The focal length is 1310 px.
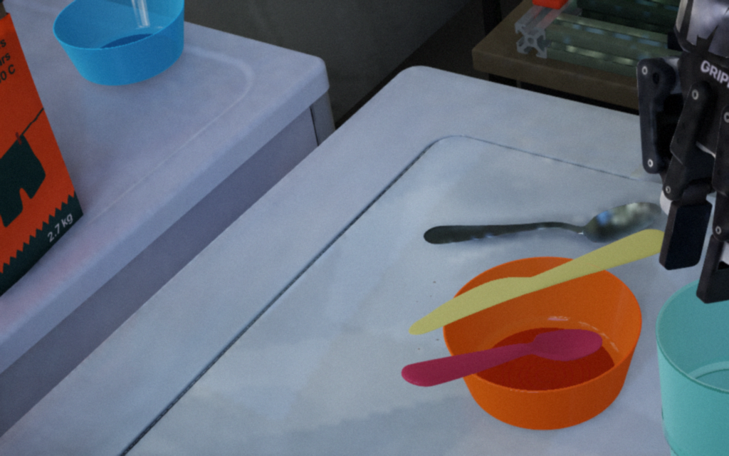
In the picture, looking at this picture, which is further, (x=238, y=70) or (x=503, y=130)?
(x=238, y=70)

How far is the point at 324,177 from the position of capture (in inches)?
40.21

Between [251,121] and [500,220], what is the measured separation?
9.93 inches

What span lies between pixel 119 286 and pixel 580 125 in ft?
1.24

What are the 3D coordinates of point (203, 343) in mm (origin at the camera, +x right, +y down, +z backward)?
(-109, 78, -891)

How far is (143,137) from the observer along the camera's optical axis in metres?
1.10

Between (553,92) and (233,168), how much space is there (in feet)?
1.71

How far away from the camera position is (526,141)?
3.345 feet

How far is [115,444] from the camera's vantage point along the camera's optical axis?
82.8cm

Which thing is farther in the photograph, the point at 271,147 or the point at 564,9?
the point at 564,9

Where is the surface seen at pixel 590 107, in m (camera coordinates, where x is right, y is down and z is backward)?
(0.180, -0.095, -1.044)

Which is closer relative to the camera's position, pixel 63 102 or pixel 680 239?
pixel 680 239

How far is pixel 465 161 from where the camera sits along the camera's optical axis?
101.0 cm

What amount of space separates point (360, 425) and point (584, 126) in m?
0.34

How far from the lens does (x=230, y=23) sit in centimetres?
236.5

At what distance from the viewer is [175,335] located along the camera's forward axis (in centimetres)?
90.1

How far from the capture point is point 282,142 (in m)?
1.13

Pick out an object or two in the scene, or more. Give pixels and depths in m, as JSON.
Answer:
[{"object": "yellow knife", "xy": [438, 317], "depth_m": 0.804}, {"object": "pink spoon", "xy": [565, 340], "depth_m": 0.832}, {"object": "silver spoon", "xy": [614, 224], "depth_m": 0.921}]
